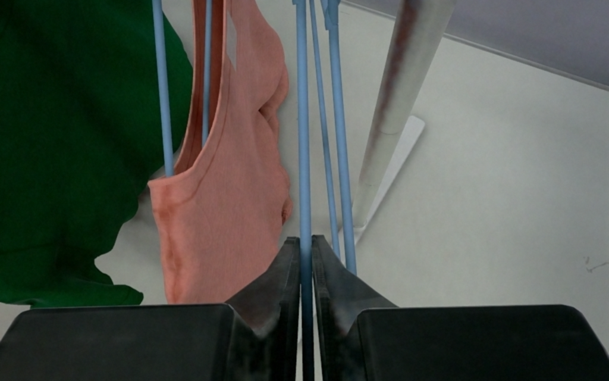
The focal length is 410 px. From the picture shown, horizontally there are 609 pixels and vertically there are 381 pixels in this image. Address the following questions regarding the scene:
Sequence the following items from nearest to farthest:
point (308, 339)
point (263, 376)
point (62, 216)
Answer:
point (263, 376)
point (308, 339)
point (62, 216)

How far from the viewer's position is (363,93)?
24.20 inches

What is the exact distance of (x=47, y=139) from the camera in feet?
0.947

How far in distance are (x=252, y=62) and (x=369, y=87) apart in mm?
297

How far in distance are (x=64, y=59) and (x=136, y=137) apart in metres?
0.147

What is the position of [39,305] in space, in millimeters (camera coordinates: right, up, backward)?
(-181, -78, -279)

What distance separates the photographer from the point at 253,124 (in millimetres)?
536

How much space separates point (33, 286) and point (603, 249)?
64.0cm

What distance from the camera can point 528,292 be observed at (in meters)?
0.534

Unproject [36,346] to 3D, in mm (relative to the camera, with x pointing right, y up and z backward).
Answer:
(-24, -14, -37)

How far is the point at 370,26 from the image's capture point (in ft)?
2.119

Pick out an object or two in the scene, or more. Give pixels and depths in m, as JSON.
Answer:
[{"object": "blue hanger", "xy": [171, 171], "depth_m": 0.192}]

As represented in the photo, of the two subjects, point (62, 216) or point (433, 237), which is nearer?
point (62, 216)

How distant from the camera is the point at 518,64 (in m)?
0.623

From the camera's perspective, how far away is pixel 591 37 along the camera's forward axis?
57.3cm

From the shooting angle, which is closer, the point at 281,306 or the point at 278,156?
the point at 281,306

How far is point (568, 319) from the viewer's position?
3.7 cm

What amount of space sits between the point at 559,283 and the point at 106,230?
54.8 centimetres
